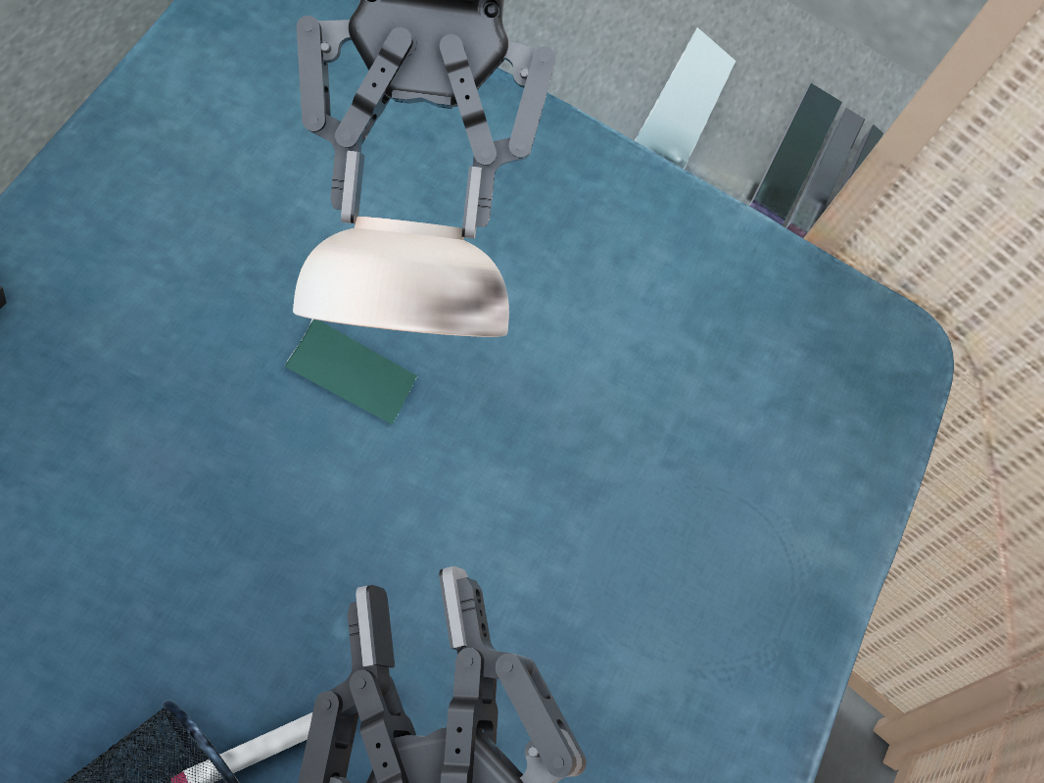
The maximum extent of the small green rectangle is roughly nine centimetres.
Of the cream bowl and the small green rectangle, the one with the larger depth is the small green rectangle.
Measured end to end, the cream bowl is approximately eleven centimetres.
